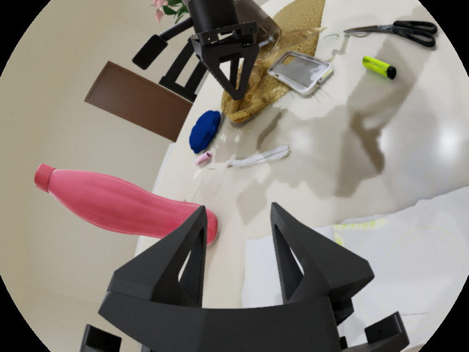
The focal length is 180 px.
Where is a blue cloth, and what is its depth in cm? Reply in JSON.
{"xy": [198, 141], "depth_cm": 42.4}
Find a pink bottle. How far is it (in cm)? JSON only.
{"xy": [122, 216], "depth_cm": 18.6}
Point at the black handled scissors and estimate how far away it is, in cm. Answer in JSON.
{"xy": [358, 29], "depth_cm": 17.0}
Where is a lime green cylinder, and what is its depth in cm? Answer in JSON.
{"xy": [386, 73], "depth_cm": 12.5}
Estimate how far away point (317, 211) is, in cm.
17.1
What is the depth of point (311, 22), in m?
0.27
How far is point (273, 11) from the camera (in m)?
0.47
